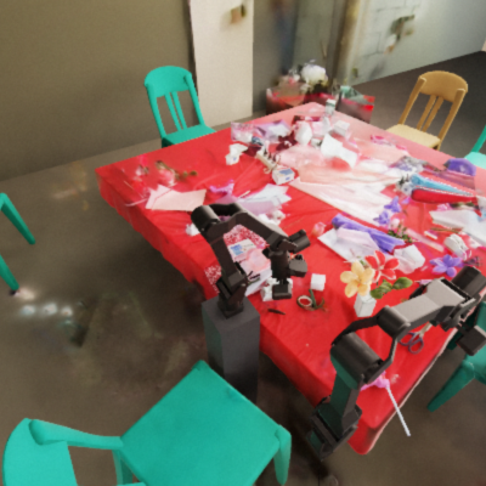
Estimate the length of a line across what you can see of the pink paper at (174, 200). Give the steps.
Real span ~ 23.3 cm
Edges: (156, 200), (204, 200)
Apparent span = 204 - 156 = 48 px
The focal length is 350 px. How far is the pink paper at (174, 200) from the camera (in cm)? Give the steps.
Distance = focal length * real span / apparent span = 350 * 23.3 / 48 = 169.9 cm
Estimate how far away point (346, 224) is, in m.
1.60
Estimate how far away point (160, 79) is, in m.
2.48
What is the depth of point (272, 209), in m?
1.69
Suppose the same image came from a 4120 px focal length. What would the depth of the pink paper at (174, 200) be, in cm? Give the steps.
Distance = focal length * real span / apparent span = 4120 * 23.3 / 48 = 1999.9 cm
